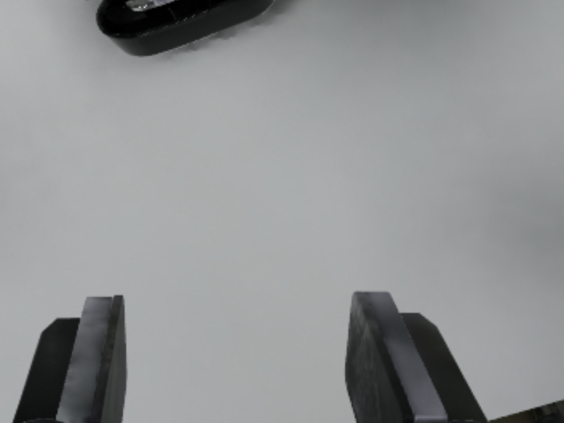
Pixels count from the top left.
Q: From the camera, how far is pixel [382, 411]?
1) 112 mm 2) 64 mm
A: 1
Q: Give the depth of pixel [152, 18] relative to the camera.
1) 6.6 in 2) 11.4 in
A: 2
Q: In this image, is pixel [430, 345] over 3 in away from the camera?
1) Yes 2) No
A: 1
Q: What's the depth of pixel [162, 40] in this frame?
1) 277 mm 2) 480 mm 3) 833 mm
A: 1
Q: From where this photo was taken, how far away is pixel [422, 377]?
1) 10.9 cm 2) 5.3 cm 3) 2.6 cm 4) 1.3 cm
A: 1
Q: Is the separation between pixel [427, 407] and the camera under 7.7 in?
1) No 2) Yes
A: 2
